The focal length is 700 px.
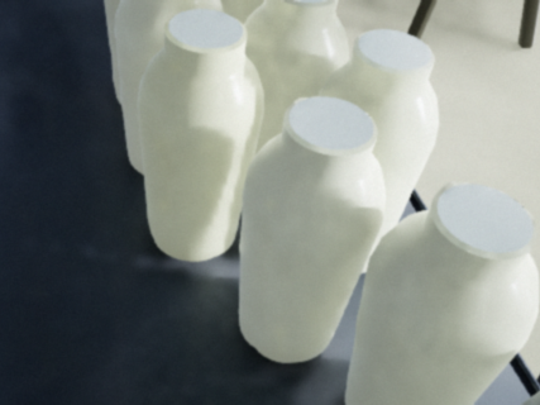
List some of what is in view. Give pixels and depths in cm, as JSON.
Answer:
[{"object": "creamy white bottle", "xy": [339, 200], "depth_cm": 30.1}]

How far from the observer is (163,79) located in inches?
13.67

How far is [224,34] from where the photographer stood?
0.344 metres

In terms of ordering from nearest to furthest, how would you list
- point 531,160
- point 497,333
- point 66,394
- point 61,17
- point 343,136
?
1. point 497,333
2. point 343,136
3. point 66,394
4. point 61,17
5. point 531,160

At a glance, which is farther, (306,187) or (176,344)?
(176,344)

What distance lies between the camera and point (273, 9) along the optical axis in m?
0.385

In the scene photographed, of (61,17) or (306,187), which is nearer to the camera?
(306,187)

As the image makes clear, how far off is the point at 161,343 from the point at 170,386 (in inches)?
1.07

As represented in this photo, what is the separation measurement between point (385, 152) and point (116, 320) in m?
0.174

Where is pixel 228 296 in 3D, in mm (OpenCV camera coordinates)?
(-25, 56, 415)

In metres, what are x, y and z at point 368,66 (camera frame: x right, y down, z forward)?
(0.048, -0.066, 0.343)

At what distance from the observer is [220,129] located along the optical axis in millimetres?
351

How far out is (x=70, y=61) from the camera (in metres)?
0.568

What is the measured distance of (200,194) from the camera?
0.381 m

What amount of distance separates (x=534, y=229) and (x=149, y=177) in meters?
0.207

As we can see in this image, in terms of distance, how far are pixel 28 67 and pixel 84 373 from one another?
28.7 centimetres

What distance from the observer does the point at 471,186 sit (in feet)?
0.929

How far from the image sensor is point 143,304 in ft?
1.324
